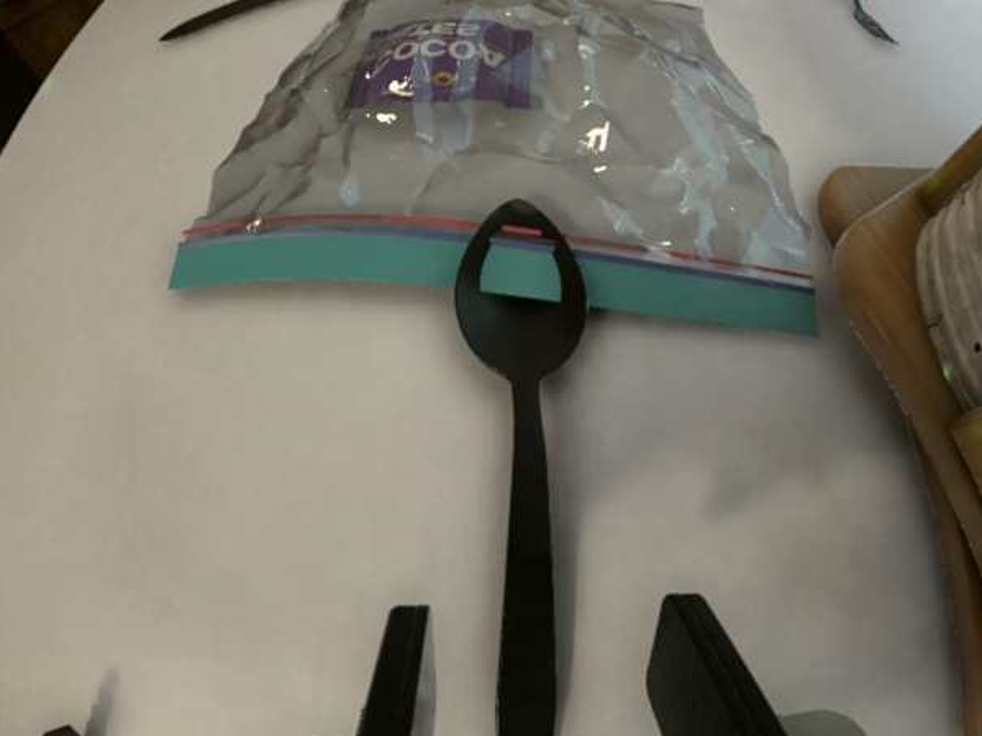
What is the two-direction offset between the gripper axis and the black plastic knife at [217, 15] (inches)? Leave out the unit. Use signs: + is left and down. [5.2, -7.7]
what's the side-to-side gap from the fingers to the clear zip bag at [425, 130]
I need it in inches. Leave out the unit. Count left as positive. 1.0
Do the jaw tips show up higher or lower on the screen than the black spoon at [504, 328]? lower
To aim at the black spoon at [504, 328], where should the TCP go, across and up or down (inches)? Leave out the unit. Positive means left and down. [0.2, -1.8]
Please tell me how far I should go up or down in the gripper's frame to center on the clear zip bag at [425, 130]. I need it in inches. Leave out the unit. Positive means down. -3.9
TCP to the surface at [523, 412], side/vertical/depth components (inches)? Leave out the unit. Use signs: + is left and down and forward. [0.1, -1.1, 1.6]
